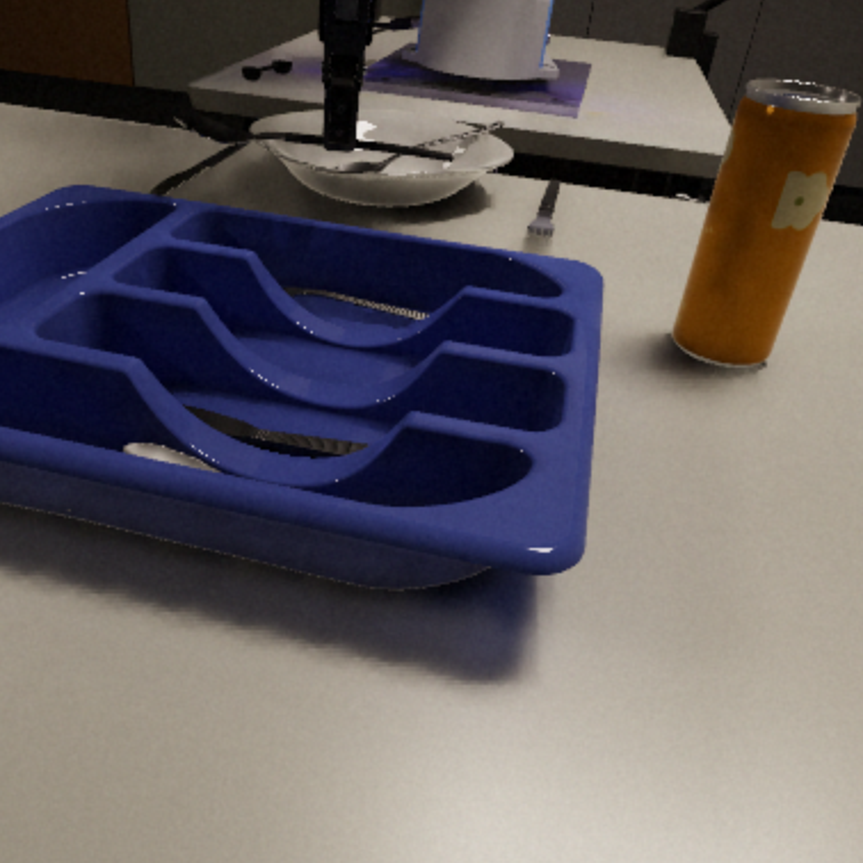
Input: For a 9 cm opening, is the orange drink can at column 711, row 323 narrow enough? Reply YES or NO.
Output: YES
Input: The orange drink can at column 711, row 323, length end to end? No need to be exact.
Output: About 16 cm
